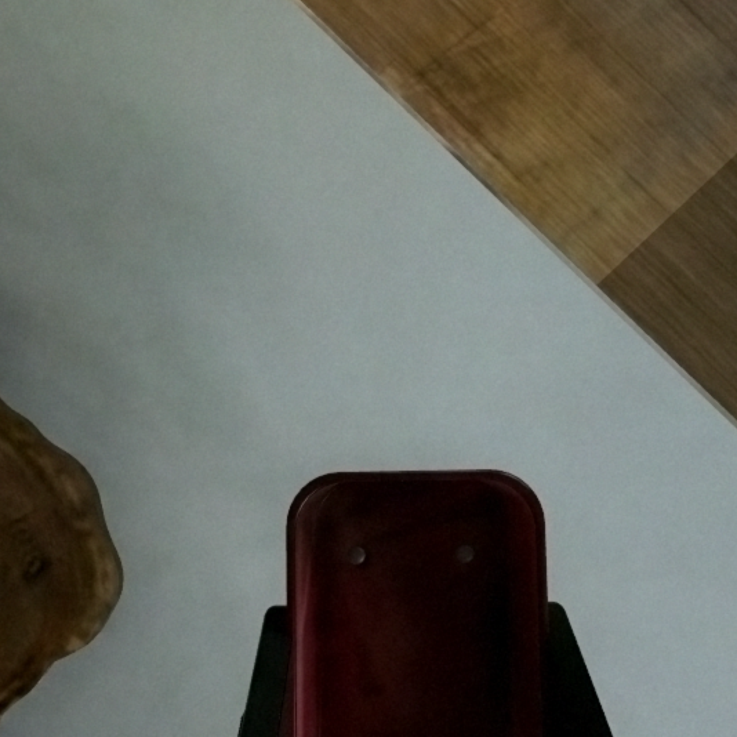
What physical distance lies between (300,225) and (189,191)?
41 mm

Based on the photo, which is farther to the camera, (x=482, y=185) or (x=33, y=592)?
(x=482, y=185)

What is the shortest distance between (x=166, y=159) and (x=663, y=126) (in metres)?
0.996

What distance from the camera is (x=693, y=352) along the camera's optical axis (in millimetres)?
921

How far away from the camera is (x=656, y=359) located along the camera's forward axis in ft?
0.618

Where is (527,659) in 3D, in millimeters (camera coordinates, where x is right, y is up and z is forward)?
(32, -58, 107)

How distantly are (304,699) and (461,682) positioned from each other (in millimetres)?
35

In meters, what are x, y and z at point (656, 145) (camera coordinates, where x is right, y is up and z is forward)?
(0.496, 0.385, 0.922)

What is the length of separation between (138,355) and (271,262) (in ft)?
0.187

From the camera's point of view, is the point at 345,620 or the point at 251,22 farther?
the point at 251,22

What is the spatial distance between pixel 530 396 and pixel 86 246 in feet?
0.543

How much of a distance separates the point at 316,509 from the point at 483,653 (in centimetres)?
4.8

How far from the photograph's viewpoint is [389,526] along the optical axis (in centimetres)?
12.0

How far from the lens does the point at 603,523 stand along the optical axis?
0.188m

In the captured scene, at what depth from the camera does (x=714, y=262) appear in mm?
921

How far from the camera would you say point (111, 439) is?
0.189m

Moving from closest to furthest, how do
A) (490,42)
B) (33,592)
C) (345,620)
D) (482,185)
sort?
(345,620) → (33,592) → (482,185) → (490,42)

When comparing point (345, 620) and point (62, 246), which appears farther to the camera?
point (62, 246)

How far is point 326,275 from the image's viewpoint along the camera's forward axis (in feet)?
0.620

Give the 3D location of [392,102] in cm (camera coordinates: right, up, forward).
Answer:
(0.8, 9.4, 18.9)

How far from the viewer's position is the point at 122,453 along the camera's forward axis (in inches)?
7.45

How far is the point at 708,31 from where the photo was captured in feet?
3.024

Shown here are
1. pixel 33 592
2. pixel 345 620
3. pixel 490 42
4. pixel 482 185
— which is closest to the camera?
pixel 345 620
